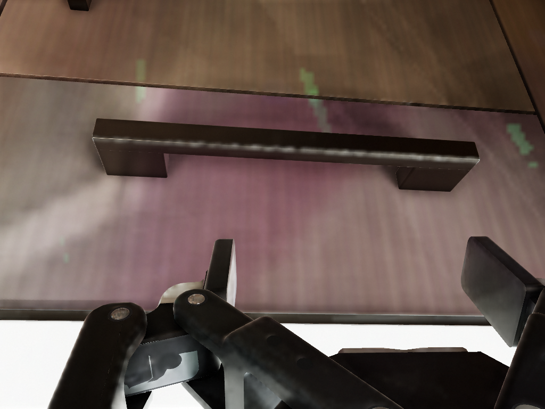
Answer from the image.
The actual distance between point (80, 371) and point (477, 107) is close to 305 mm.
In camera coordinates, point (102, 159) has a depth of 229 mm.
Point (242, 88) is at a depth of 288 mm.
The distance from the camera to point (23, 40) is 285 mm.
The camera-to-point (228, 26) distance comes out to 316 mm.
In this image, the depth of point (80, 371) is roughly 87 mm.
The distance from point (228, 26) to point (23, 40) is 138 mm.
